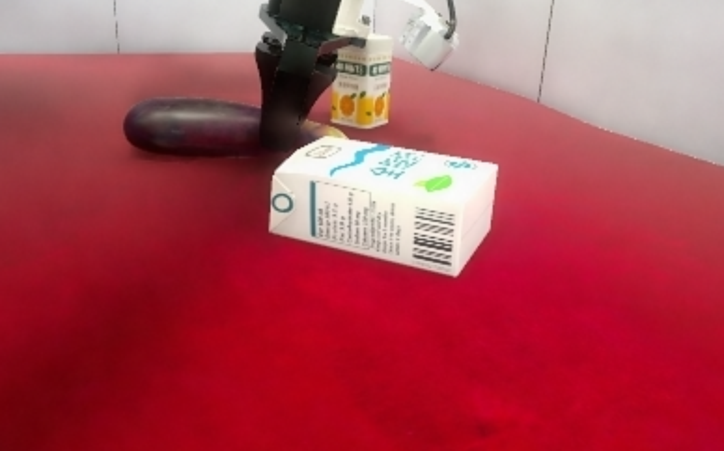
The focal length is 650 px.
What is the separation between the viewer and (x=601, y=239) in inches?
14.58

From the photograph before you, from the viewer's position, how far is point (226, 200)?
1.317 feet

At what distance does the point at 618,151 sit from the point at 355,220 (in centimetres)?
33.1

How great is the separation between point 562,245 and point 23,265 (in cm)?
27.2

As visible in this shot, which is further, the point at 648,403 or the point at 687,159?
the point at 687,159

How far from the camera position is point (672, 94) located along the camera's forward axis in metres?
0.604

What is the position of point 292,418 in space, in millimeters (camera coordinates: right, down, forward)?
(-22, 63, 218)

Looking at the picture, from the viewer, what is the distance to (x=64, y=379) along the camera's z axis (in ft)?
0.769

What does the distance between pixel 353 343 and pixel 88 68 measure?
2.164 ft

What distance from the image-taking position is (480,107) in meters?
0.706

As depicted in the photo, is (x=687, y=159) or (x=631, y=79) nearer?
(x=687, y=159)

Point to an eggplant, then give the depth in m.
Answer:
[146, 127], 0.453 m

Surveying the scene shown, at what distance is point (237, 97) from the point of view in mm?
679

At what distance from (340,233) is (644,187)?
25.8cm

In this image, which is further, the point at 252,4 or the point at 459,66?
the point at 252,4

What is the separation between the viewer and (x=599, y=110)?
68.7cm

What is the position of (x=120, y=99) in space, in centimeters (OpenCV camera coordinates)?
(-23.2, -12.2, 64.0)

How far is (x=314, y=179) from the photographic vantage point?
0.331 meters
